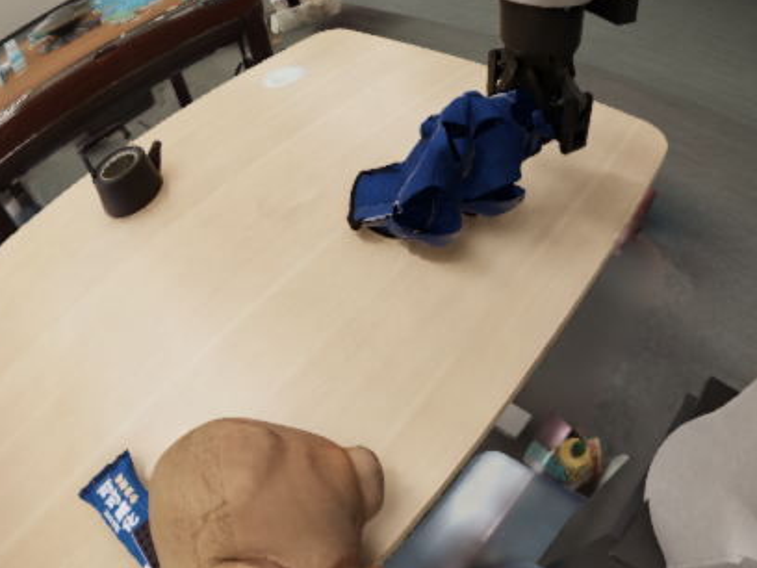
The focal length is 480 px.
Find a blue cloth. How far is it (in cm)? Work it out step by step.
Pixel: (479, 173)
Edge pixels: (369, 229), (541, 114)
Apparent size = √((541 - 369)² + (229 - 114)²) = 207 px
Real size ≈ 19.9 cm
Depth = focal length × real size / apparent size = 480 × 19.9 / 207 = 46.1 cm
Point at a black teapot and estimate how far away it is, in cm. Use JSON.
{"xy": [138, 175], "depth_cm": 52.2}
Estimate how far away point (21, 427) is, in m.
0.333
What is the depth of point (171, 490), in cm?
21.1
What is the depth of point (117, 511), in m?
0.276
